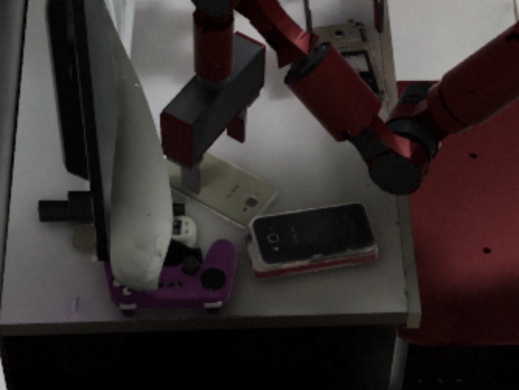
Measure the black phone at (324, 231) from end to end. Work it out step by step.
True size ≈ 14.4 cm
Endpoints: (255, 242), (371, 225)
Size in the image = √((371 - 255)² + (242 - 225)²) = 117 px
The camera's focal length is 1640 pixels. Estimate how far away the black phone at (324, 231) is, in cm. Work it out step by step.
Distance from the camera = focal length × true size / size in the image = 1640 × 14.4 / 117 = 201.8 cm
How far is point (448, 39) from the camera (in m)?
3.37
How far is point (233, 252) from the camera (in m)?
1.98
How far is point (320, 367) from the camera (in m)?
2.05
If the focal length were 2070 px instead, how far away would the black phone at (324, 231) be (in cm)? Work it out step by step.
Distance from the camera = focal length × true size / size in the image = 2070 × 14.4 / 117 = 254.8 cm
